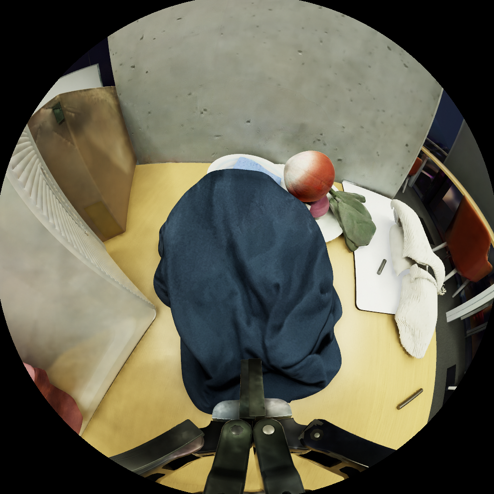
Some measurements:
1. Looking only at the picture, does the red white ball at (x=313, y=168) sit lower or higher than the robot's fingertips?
higher
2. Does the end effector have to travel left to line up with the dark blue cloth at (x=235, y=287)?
yes
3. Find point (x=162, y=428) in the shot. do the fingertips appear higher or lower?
higher
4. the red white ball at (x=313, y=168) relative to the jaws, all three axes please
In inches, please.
3.4 inches to the right; 5.6 inches up; 6.3 inches forward
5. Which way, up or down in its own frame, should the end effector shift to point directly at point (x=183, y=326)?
down
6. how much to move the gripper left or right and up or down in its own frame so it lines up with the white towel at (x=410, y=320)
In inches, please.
8.6 inches to the right; 1.6 inches down
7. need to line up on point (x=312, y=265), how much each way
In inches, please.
2.6 inches to the right; 1.2 inches up
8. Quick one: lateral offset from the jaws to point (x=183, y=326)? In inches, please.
2.3 inches to the left
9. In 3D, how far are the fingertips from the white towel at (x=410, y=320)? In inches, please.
9.0 inches
